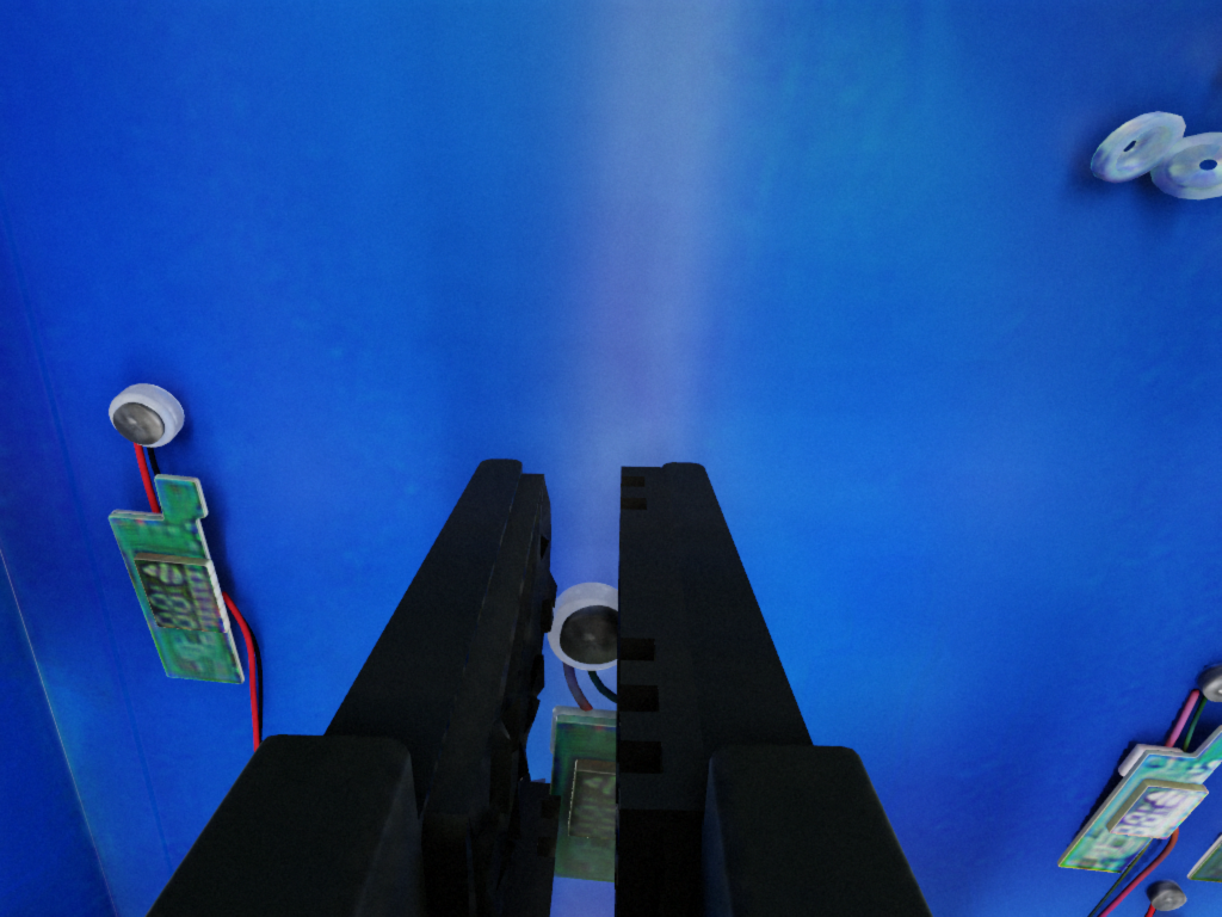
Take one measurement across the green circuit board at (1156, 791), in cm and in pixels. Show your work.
Actual span ~ 1.5 cm
Opposite edges: (1119, 766), (1190, 813)
Apparent span = sqrt((1190 - 1119)**2 + (813 - 766)**2) = 85 px
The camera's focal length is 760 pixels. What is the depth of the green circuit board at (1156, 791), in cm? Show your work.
Distance from the camera = focal length * actual span / apparent span = 760 * 1.5 / 85 = 13.4 cm
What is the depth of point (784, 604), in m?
0.116
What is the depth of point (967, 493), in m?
0.106
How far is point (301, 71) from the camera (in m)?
0.084
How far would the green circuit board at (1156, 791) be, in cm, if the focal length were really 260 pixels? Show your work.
Distance from the camera = focal length * actual span / apparent span = 260 * 1.5 / 85 = 4.6 cm
